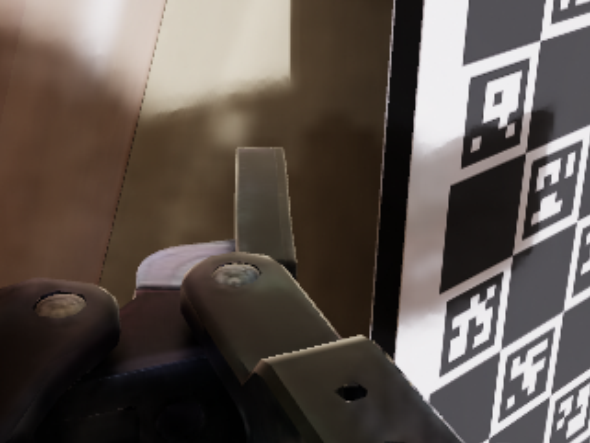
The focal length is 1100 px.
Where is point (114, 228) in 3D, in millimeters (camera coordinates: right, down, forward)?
(-29, 1, 181)

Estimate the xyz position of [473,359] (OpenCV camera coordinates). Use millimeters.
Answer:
(32, 24, 198)

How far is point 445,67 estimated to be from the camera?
161 mm

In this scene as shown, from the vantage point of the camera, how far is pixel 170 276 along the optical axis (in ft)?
0.43

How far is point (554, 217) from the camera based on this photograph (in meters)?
0.20

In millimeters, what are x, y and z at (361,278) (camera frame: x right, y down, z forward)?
(13, 11, 222)

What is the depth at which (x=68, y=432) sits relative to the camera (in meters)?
0.12

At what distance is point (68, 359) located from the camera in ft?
0.35

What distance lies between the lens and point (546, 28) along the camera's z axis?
0.18 m

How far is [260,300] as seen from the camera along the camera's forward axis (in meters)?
0.12

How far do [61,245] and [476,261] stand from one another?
69 millimetres

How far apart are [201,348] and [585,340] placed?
0.13 metres

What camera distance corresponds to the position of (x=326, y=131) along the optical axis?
20.0 centimetres

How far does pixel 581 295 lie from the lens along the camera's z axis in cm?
21.9
